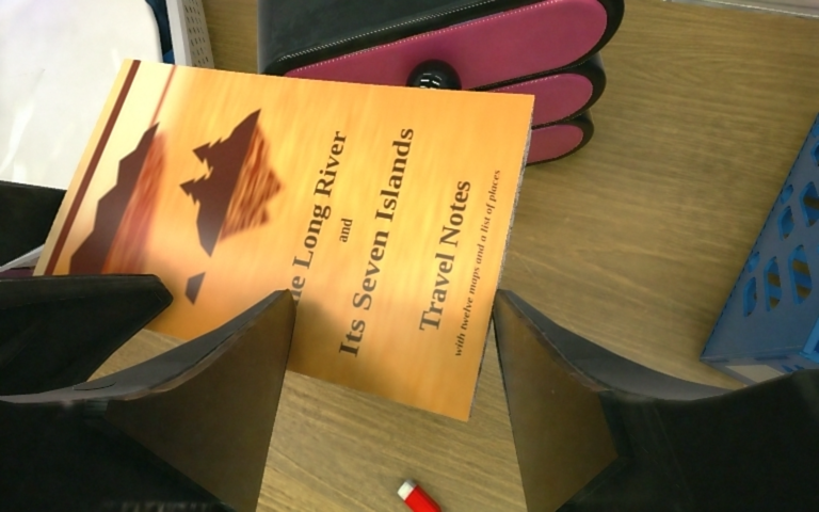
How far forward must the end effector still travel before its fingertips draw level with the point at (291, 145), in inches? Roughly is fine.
2 inches
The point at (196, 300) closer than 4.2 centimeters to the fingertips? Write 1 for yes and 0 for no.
0
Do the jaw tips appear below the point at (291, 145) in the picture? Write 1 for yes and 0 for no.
1
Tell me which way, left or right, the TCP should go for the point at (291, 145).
left
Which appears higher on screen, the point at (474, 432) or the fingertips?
the fingertips
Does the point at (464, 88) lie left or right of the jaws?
right
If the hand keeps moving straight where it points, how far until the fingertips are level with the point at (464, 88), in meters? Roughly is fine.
0.16 meters
